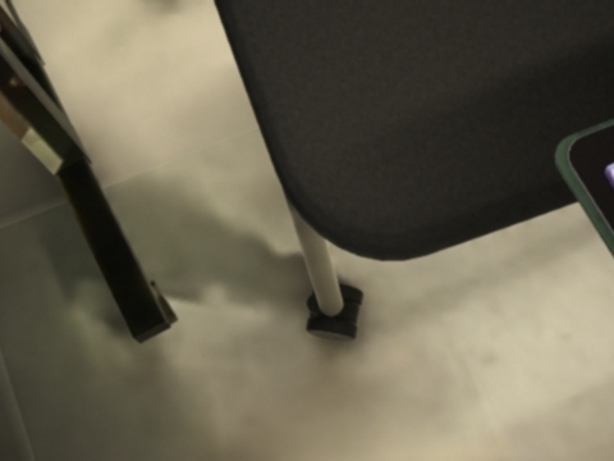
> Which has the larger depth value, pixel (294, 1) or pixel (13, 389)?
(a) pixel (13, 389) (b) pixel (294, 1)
(a) pixel (13, 389)
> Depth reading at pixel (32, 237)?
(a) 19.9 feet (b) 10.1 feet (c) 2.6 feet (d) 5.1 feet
(d) 5.1 feet
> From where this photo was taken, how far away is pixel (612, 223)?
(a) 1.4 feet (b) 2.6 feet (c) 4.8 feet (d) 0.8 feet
(b) 2.6 feet
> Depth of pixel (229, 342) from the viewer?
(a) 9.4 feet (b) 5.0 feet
(b) 5.0 feet
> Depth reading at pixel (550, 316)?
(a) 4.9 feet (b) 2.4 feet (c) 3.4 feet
(a) 4.9 feet
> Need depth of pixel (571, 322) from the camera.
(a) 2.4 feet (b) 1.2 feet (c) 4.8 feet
(c) 4.8 feet
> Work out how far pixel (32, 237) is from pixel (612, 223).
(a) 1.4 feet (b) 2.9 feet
(b) 2.9 feet
